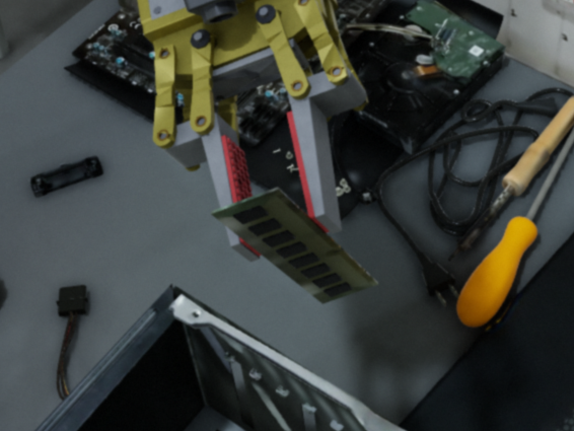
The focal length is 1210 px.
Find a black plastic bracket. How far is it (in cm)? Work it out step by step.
Location: (46, 183)
Endpoints: (31, 187), (100, 163)
Apparent span = sqrt((100 - 31)**2 + (187 - 163)**2) = 73 px
Physical span ~ 6.0 cm
Distance from the camera = focal length * physical span / apparent span = 1210 * 6.0 / 73 = 99.5 cm
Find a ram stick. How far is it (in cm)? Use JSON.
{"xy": [329, 267], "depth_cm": 58.8}
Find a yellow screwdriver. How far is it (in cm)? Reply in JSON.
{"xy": [498, 277], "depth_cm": 95.5}
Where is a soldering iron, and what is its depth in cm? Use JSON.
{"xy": [562, 127], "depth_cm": 107.3}
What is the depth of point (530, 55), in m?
2.102
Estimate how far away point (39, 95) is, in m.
1.112
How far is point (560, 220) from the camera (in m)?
1.028
